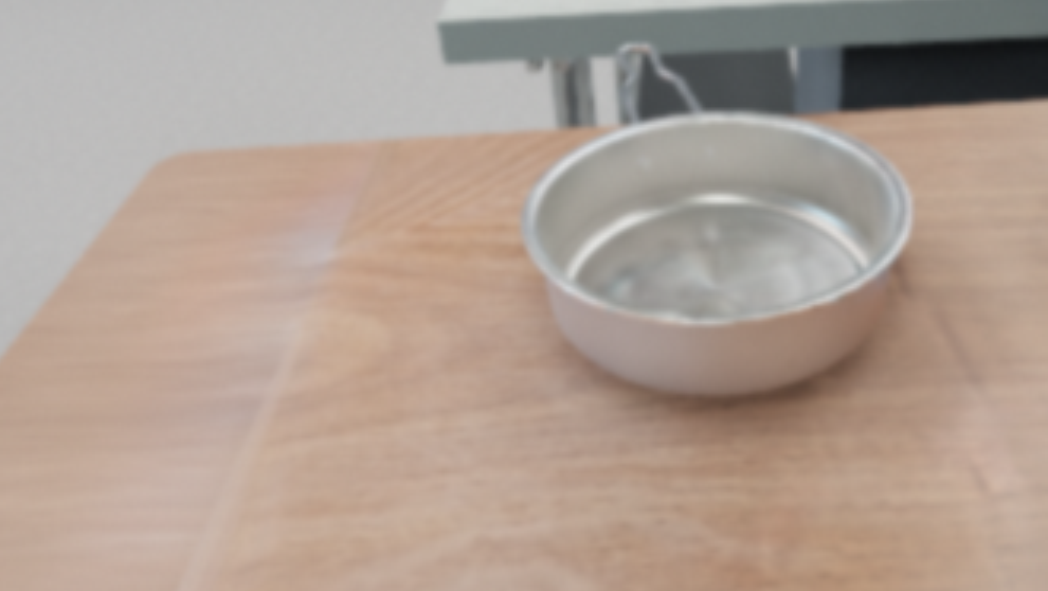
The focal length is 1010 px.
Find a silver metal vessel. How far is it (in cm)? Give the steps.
Position in the image: (690, 293)
Edges: (546, 171), (876, 320)
Apparent size = √((876 − 546)² + (320 − 171)²) = 362 px
Real size ≈ 9.7 cm
Depth = focal length × real size ÷ apparent size = 1010 × 9.7 ÷ 362 = 27.1 cm
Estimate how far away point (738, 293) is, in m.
0.274
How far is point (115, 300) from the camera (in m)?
0.306
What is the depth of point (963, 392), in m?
0.236
